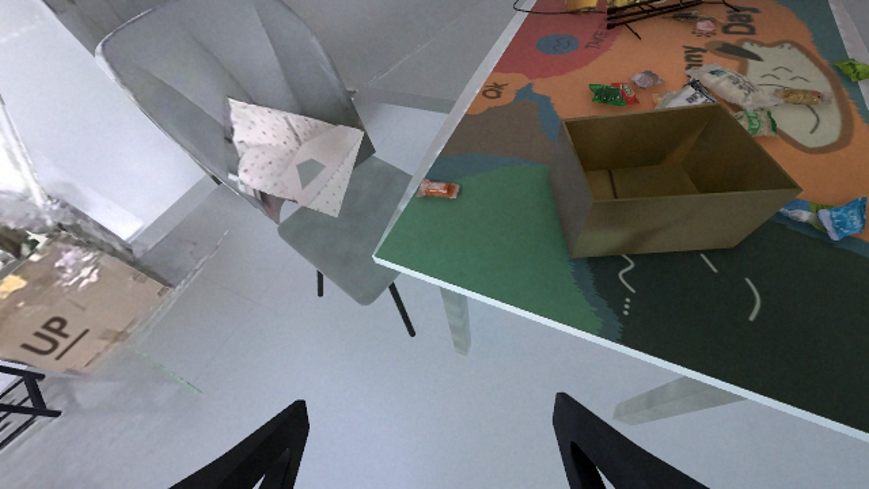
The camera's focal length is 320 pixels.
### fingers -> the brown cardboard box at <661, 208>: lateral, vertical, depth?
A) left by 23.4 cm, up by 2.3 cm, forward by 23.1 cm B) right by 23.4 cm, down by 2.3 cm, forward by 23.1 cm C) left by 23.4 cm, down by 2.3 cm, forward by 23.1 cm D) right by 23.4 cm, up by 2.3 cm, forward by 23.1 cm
D)

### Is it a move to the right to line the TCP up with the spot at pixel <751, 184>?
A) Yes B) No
A)

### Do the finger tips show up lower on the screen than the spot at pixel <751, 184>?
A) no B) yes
B)

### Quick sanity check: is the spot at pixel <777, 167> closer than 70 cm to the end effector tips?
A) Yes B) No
A)

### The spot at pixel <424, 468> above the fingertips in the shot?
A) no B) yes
A)

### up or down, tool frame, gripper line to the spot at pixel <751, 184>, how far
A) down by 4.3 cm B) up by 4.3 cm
B)

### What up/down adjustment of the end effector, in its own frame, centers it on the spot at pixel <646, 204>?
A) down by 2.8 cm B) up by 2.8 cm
B)

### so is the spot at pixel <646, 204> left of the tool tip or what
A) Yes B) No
B)

